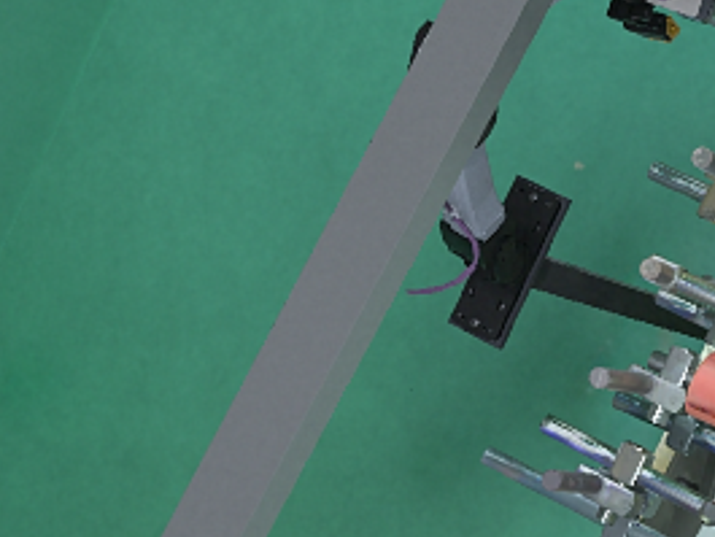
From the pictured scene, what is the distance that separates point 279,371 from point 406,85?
0.763 ft

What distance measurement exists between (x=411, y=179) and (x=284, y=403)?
19.1 cm

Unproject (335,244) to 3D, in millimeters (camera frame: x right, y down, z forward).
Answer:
(-16, -18, 1567)

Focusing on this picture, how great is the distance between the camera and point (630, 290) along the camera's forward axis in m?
3.015

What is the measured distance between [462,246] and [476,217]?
0.072 m

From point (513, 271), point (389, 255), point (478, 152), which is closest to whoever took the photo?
point (389, 255)

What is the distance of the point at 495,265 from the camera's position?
2.576 metres

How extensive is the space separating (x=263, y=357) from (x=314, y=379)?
0.154 feet

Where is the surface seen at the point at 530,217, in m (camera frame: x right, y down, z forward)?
(0.219, -0.065, 2.671)

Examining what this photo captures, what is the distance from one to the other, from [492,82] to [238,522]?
0.376m

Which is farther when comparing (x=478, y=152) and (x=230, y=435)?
(x=478, y=152)

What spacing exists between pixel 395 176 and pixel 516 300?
44.96 inches

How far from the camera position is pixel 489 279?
2.626 m

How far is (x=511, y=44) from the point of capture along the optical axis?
60.40 inches

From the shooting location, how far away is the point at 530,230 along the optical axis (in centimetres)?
266.8

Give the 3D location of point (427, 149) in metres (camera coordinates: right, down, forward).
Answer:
(0.051, -0.087, 1.542)

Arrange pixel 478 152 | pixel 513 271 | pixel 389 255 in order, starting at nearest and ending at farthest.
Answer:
1. pixel 389 255
2. pixel 478 152
3. pixel 513 271

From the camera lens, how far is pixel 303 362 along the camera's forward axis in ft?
5.140

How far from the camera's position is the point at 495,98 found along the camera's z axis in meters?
1.555

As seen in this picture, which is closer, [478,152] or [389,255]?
[389,255]

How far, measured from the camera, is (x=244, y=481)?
1577 millimetres

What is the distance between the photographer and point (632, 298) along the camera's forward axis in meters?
3.037
